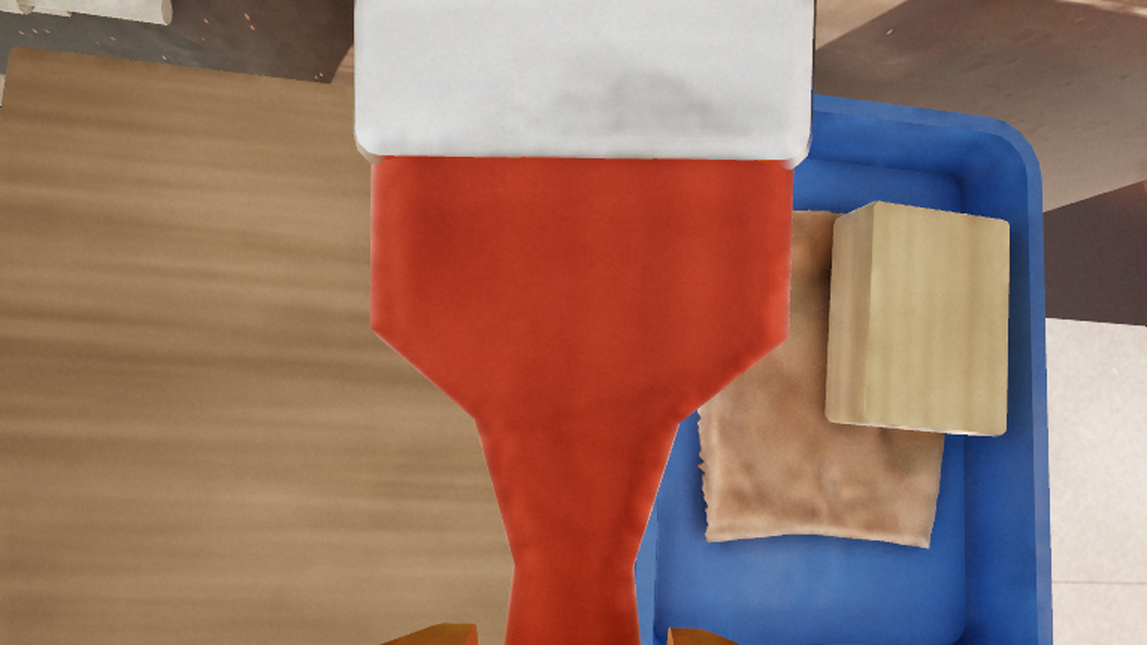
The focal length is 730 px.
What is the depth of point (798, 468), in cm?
30.3
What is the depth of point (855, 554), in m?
0.31
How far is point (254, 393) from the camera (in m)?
0.28
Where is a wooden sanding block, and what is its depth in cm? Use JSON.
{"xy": [941, 309], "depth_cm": 28.5}
